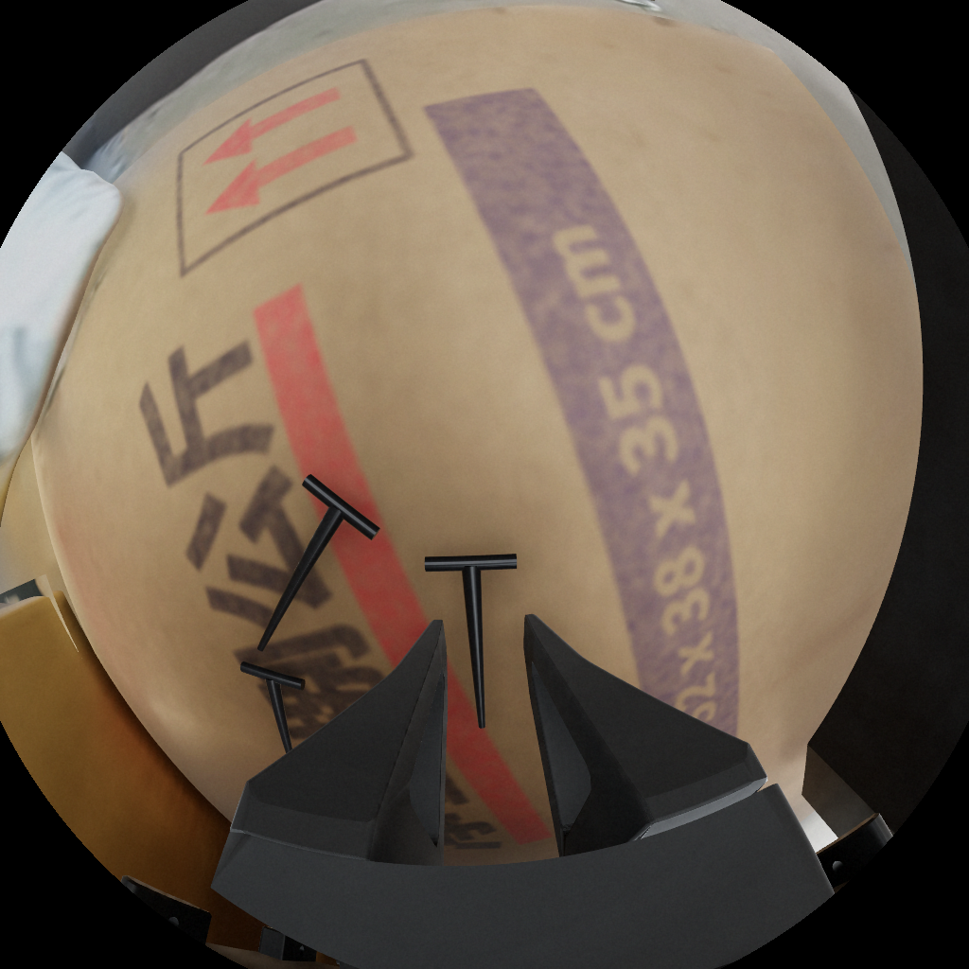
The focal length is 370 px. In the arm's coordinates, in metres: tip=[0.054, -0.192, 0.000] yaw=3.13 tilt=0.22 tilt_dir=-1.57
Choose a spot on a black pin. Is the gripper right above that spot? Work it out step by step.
Black pin: at (335, 502)
Spot straight below the gripper: (482, 613)
Gap right in the picture ≈ -0.043 m
Gap up in the picture ≈ 0.040 m
Picture right, in the arm's axes = (cos(yaw), sin(yaw)) = (cos(3.13), sin(3.13)) = (-1.000, 0.012)
Picture up, in the arm's axes = (-sin(yaw), cos(yaw)) = (-0.012, -1.000)
Move = gap right × picture right + gap up × picture up = -0.043 × (-1.000, 0.012) + 0.040 × (-0.012, -1.000) = (0.043, -0.041) m
Goal = tip + move = (0.054, -0.192) + (0.043, -0.041) = (0.097, -0.233) m
Length of the move = √(0.043² + (-0.041)²) = 0.059 m
Lined up (within 0.02 m)? 0.059 ≥ 0.02, so no
